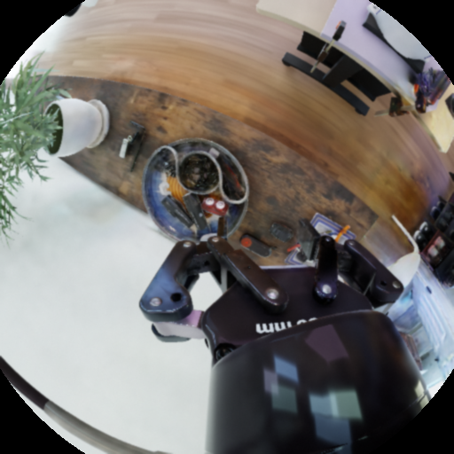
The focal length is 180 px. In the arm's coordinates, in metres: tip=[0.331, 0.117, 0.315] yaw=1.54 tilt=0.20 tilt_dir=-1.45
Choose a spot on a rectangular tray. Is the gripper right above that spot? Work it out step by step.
Rectangular tray: at (321, 220)
Going straight down, the gripper lands at: (265, 169)
Offset right in the image ~ 0.148 m
Offset up in the image ~ -0.103 m
Image right, in the arm's axes = (cos(yaw), sin(yaw)) = (cos(1.54), sin(1.54)) = (0.031, 1.000)
Image up, in the arm's axes = (-sin(yaw), cos(yaw)) = (-1.000, 0.031)
Move = offset right * image right + offset up * image up = 0.148 * (0.031, 1.000) + (-0.103) * (-1.000, 0.031) = (0.108, 0.145) m
Target = tip + move = (0.331, 0.117) + (0.108, 0.145) = (0.439, 0.262) m
Distance to move = sqrt(0.108**2 + 0.145**2) = 0.181 m
Lined up (within 0.02 m)? 0.181 >= 0.02, so no
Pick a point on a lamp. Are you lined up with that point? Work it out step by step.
Lamp: at (173, 208)
Going straight down, the gripper lands at: (265, 169)
Offset right in the image ~ -0.221 m
Offset up in the image ~ -0.096 m
Image right, in the arm's axes = (cos(yaw), sin(yaw)) = (cos(1.54), sin(1.54)) = (0.031, 1.000)
Image up, in the arm's axes = (-sin(yaw), cos(yaw)) = (-1.000, 0.031)
Move = offset right * image right + offset up * image up = -0.221 * (0.031, 1.000) + (-0.096) * (-1.000, 0.031) = (0.089, -0.224) m
Target = tip + move = (0.331, 0.117) + (0.089, -0.224) = (0.420, -0.107) m
Distance to move = sqrt(0.089**2 + (-0.224)**2) = 0.241 m
Lined up (within 0.02 m)? 0.241 >= 0.02, so no
